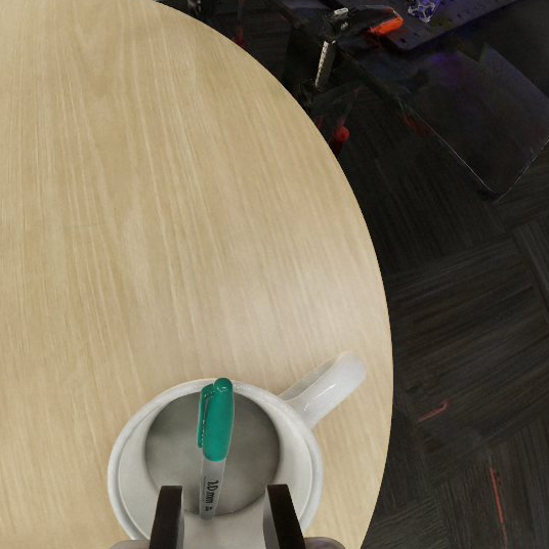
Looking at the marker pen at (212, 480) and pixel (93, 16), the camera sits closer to the marker pen at (212, 480).
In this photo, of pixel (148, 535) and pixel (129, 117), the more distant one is pixel (129, 117).
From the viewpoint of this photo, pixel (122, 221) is 11.2 inches away.
